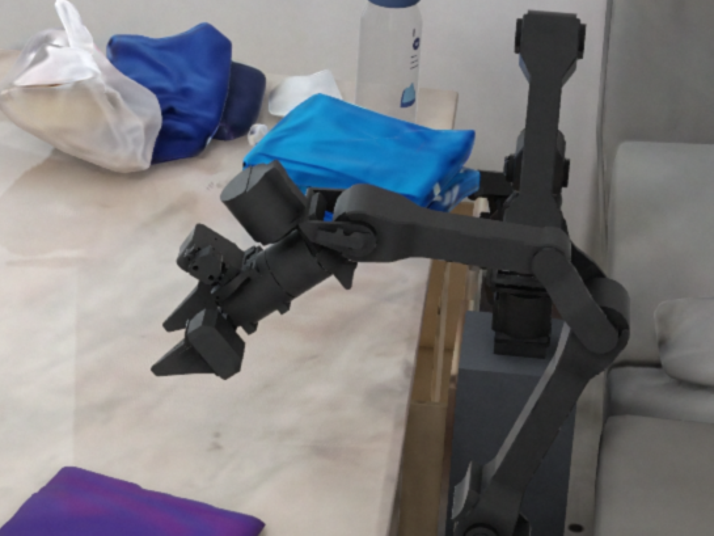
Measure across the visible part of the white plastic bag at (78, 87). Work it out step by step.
Physical size: about 21.2 cm
Edge pixels: (22, 49), (155, 141)
Size in the image = sqrt((155 - 22)^2 + (141 - 49)^2) = 162 px
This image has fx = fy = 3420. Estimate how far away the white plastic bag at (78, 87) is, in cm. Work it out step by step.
Distance = focal length * physical size / size in the image = 3420 * 21.2 / 162 = 447.6 cm
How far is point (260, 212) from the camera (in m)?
3.306
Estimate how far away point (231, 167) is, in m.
4.409
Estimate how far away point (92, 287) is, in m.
4.109
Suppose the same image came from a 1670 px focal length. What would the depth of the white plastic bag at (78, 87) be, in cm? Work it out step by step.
Distance = focal length * physical size / size in the image = 1670 * 21.2 / 162 = 218.5 cm
